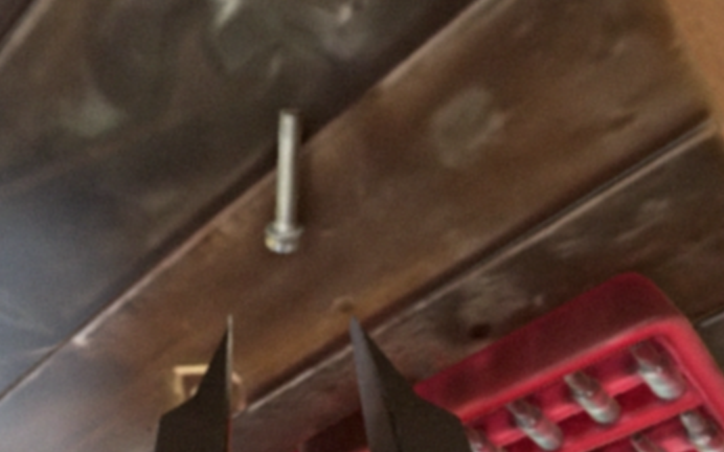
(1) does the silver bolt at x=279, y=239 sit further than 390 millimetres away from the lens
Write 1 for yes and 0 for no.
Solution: 0
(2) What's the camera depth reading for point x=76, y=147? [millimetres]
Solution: 152
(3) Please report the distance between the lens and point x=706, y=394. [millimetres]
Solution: 224
